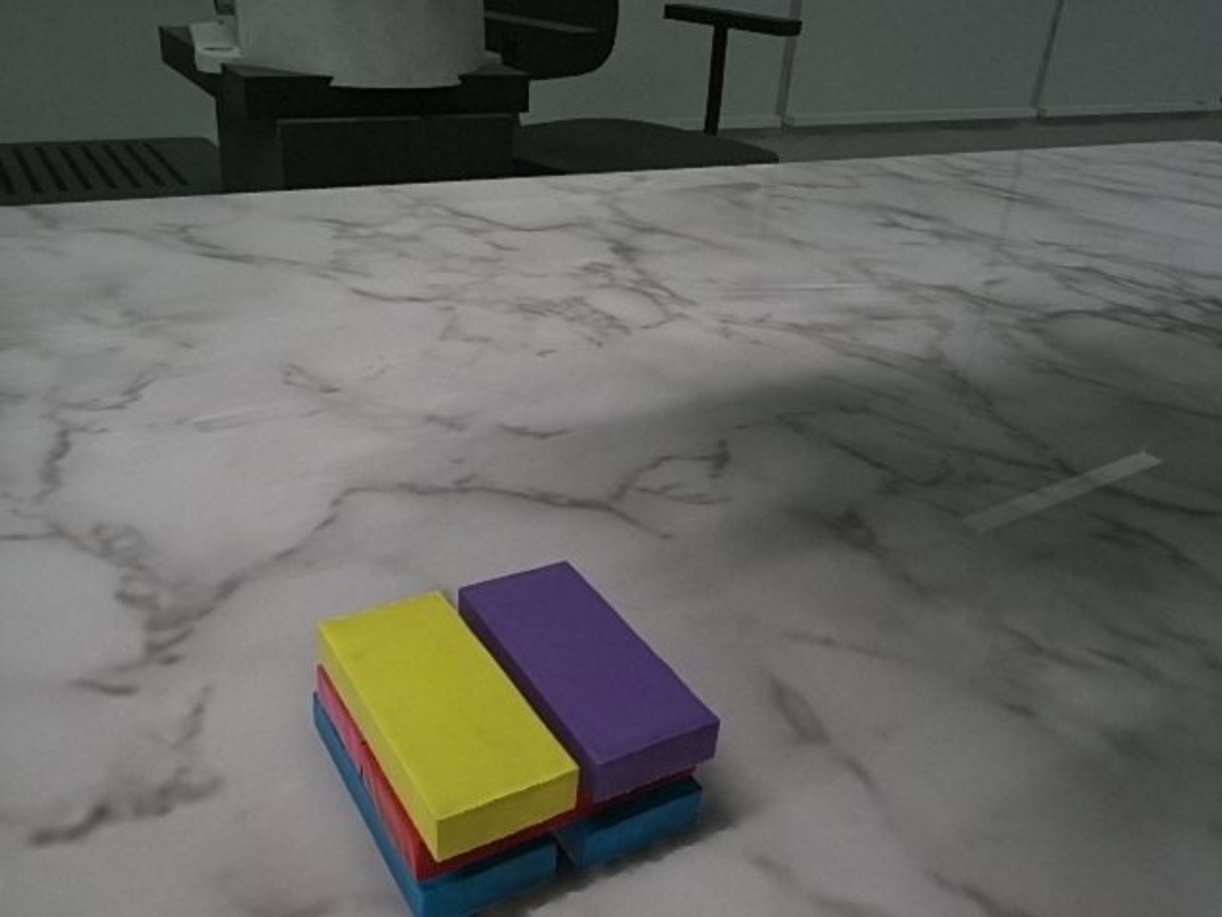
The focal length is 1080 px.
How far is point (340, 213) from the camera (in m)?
0.423
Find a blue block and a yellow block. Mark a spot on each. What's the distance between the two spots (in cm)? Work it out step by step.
Blue block: at (457, 889), depth ~ 13.5 cm
Yellow block: at (466, 709), depth ~ 14.2 cm
Gap across the image ~ 2.1 cm
Depth gap = 14.2 - 13.5 = 0.7 cm
Straight-line distance = sqrt(gap across the image**2 + depth gap**2) = sqrt(2.1**2 + 0.7**2) = 2.2 cm
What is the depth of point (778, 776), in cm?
16.5
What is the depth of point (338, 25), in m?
0.583
